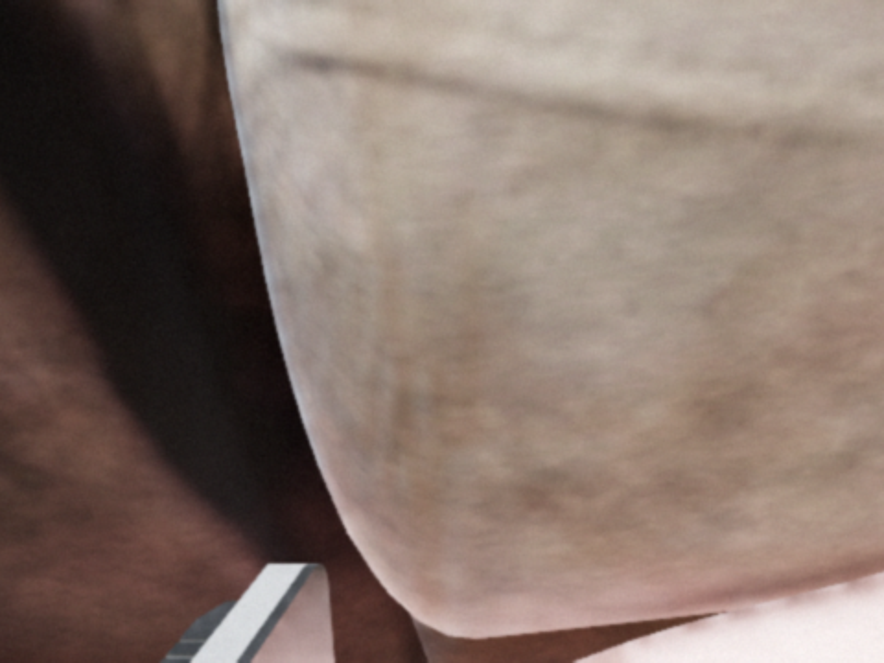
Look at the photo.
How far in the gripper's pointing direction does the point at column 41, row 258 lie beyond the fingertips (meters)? That'd be 0.018 meters.
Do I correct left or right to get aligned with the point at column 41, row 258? Left, as far as I can tell.
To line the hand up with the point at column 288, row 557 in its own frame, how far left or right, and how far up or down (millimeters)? Go 73 millimeters left and 27 millimeters down.
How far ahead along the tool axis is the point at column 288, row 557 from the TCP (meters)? About 0.079 meters along the axis.
